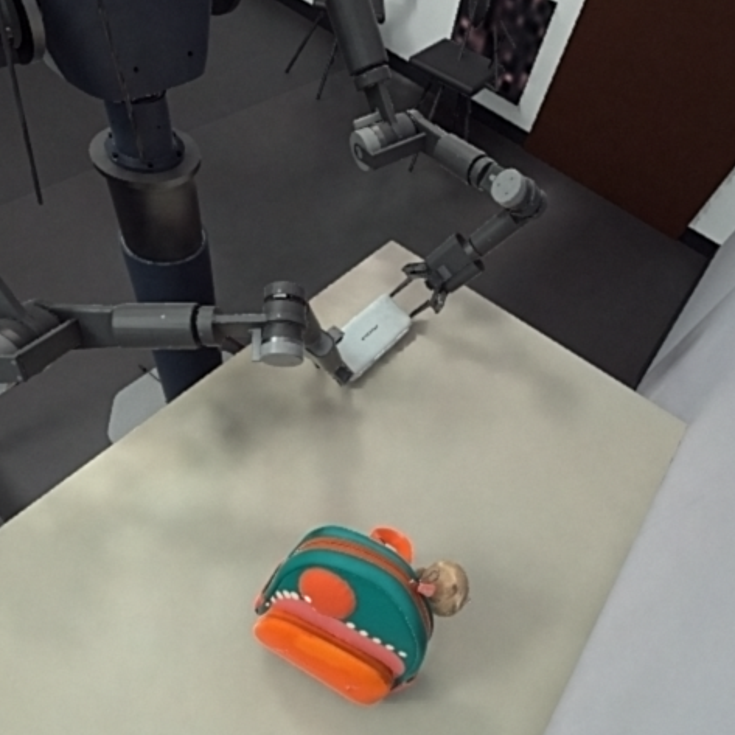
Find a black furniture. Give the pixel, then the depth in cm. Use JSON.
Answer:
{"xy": [454, 75], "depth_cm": 259.0}

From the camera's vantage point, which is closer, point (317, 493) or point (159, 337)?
point (159, 337)

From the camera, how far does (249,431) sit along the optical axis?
3.126ft

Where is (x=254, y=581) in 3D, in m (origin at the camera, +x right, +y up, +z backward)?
(-0.171, -0.332, -0.800)

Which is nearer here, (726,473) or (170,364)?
(726,473)

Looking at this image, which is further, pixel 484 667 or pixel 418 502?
pixel 418 502

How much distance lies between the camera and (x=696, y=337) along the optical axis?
167.7 cm

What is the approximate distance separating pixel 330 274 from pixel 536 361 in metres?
1.334

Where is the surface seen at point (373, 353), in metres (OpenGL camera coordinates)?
(0.016, 0.023, -1.060)

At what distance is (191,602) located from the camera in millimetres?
772

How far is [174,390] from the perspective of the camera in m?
1.507

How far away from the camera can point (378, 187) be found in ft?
9.003

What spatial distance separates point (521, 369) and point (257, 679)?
2.548 ft

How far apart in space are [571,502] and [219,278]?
1696mm

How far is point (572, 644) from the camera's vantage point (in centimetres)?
80.4

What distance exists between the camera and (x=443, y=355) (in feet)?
3.700

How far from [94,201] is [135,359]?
0.873 meters

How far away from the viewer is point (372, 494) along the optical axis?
91.2 cm
